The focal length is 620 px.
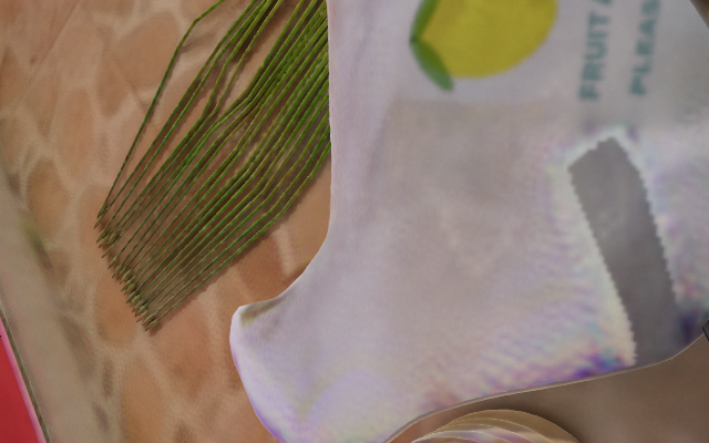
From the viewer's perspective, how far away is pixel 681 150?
0.883ft

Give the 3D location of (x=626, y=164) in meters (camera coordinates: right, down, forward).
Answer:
(0.120, -0.025, 0.276)

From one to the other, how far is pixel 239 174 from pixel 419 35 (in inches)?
12.41

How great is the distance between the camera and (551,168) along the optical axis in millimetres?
290

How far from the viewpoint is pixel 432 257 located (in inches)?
12.39

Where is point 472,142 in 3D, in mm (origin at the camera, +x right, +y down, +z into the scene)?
(58, -39, 305)

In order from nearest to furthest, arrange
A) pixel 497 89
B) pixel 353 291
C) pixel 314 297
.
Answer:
1. pixel 497 89
2. pixel 353 291
3. pixel 314 297

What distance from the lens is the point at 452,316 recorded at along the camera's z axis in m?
0.319

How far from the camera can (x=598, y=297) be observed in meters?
0.290

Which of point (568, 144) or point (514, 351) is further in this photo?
point (514, 351)

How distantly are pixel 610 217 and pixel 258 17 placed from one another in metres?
0.412

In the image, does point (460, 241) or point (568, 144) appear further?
point (460, 241)

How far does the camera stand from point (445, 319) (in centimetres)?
32.1

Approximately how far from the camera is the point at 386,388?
0.350 metres

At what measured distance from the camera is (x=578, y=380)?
0.318m

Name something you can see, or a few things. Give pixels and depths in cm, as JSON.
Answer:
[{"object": "chive stalk", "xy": [247, 10], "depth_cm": 59.3}]

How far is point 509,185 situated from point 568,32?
0.075 meters

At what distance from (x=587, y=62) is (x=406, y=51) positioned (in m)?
0.088
